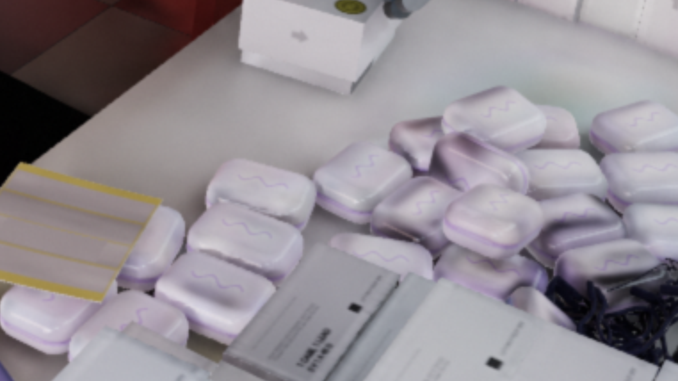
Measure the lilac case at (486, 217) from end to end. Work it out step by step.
Real span ≈ 5.4 cm
Edges: (450, 203), (535, 237)
Span in pixels = √((535 − 450)² + (237 − 203)²) = 92 px
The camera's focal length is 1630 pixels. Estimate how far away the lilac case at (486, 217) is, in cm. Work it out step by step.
Depth = focal length × real span ÷ span in pixels = 1630 × 5.4 ÷ 92 = 95.7 cm
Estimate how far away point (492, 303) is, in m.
0.660
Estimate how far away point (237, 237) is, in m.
0.931
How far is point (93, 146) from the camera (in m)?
1.039
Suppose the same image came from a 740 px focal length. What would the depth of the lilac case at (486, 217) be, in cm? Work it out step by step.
Depth = focal length × real span ÷ span in pixels = 740 × 5.4 ÷ 92 = 43.4 cm
